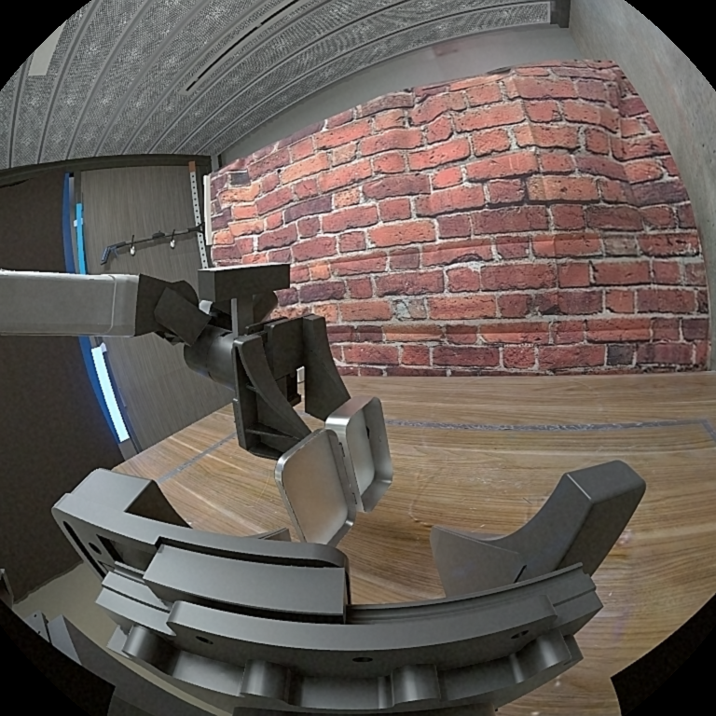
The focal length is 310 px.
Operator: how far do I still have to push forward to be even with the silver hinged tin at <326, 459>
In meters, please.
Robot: 0.076 meters
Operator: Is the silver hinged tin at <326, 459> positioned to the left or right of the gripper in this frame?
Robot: left
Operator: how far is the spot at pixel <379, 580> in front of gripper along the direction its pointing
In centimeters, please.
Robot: 8.5 centimeters
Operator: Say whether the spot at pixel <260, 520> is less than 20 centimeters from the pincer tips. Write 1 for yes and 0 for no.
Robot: 0
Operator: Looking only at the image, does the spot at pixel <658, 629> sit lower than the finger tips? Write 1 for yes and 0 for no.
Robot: 1
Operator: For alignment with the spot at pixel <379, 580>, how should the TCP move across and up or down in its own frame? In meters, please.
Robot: 0.024 meters to the right, 0.188 meters down
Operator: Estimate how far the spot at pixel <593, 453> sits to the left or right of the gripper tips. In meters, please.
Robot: 0.376 meters to the right
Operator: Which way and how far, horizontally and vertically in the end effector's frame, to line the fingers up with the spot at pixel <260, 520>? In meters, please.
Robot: 0.147 meters to the left, 0.224 meters down
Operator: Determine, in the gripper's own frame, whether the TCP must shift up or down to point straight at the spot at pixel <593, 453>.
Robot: down
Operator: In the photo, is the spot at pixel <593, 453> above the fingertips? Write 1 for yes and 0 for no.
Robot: 1
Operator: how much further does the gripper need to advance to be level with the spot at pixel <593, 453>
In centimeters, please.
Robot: 20.1 centimeters
